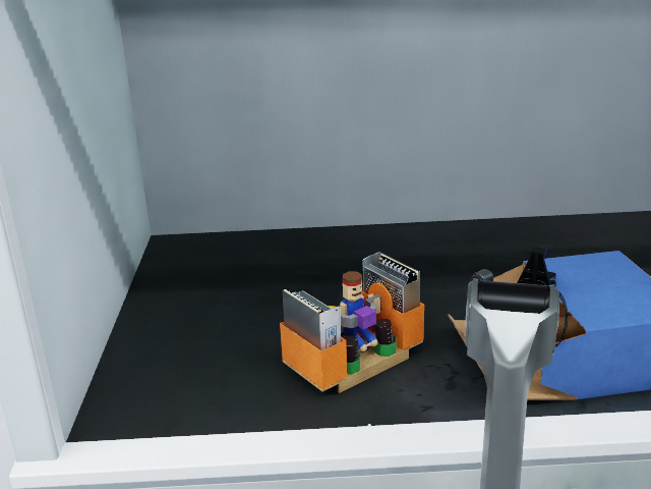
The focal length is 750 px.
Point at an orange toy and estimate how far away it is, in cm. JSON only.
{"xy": [297, 351], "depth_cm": 119.2}
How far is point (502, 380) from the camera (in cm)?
77.5
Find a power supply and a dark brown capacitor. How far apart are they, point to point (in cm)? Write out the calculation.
Power supply: at (303, 312), depth: about 115.2 cm
Dark brown capacitor: at (379, 329), depth: about 122.5 cm
Gap across the image: about 12.7 cm
Depth gap = 122.5 - 115.2 = 7.3 cm
Total distance = sqrt(gap across the image^2 + depth gap^2) = sqrt(12.7^2 + 7.3^2) = 14.6 cm
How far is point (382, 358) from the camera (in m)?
1.236
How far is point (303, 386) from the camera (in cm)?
121.1
